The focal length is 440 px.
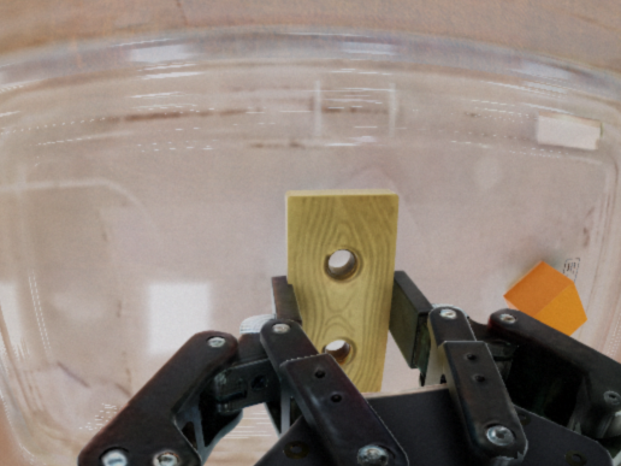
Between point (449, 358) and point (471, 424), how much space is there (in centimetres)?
2.4

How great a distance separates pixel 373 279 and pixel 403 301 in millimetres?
15

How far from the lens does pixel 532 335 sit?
0.12m

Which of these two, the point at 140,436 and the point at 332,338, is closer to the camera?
the point at 140,436

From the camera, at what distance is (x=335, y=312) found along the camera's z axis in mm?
161

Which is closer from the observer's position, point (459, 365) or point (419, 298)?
point (459, 365)

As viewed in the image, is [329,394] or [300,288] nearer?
[329,394]

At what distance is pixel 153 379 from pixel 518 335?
0.10m

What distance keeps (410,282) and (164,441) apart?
0.352 ft

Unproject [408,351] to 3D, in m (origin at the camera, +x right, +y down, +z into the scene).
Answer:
(0.033, 0.039, 0.143)

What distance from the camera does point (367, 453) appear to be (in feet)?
0.22

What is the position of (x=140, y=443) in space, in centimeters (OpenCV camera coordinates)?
(-3.2, 4.1, 7.3)

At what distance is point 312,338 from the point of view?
0.16m

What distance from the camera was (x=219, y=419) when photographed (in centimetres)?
11.4

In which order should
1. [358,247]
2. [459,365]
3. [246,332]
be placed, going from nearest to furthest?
1. [459,365]
2. [246,332]
3. [358,247]

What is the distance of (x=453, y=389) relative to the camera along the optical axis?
0.298 feet

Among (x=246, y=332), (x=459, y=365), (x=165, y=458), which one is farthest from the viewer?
(x=246, y=332)

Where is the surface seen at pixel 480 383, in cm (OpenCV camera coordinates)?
(3.8, 3.2, 8.8)

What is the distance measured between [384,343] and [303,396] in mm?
88

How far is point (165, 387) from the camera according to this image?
9.2 centimetres

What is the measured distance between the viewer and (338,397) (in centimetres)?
8.6

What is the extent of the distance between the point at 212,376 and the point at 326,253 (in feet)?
0.21

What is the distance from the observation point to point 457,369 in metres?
0.09
